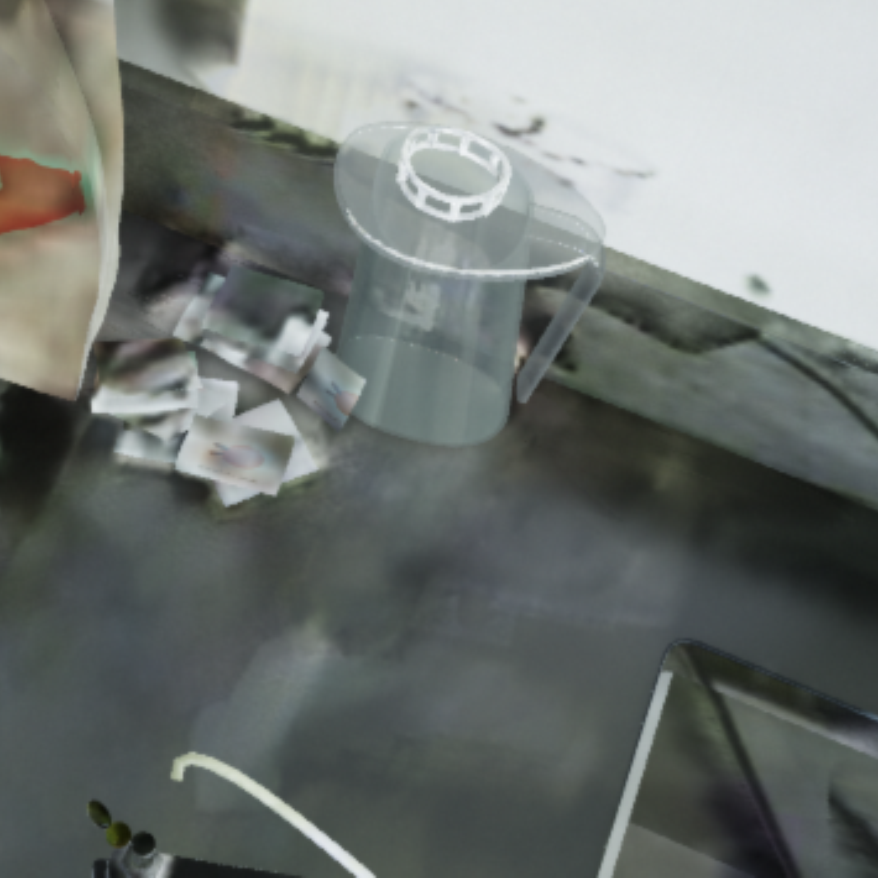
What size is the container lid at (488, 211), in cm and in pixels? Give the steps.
True span ~ 13.4 cm
Opposite edges: (334, 173), (603, 241)
Apparent span = sqrt((603 - 334)**2 + (241 - 173)**2) = 277 px
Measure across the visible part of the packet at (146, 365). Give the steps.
True span ~ 5.3 cm
Opposite edges: (99, 370), (192, 361)
Apparent span = sqrt((192 - 99)**2 + (370 - 361)**2) = 93 px
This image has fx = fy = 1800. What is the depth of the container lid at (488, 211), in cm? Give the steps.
Distance from the camera = focal length * true span / apparent span = 1800 * 13.4 / 277 = 87.1 cm
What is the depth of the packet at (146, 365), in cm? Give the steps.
Distance from the camera = focal length * true span / apparent span = 1800 * 5.3 / 93 = 102.6 cm
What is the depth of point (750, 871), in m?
1.111
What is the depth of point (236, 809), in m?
0.876
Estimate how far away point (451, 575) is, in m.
0.964
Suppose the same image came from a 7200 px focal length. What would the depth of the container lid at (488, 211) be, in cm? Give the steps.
Distance from the camera = focal length * true span / apparent span = 7200 * 13.4 / 277 = 348.3 cm
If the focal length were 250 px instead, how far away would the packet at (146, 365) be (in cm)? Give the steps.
Distance from the camera = focal length * true span / apparent span = 250 * 5.3 / 93 = 14.2 cm
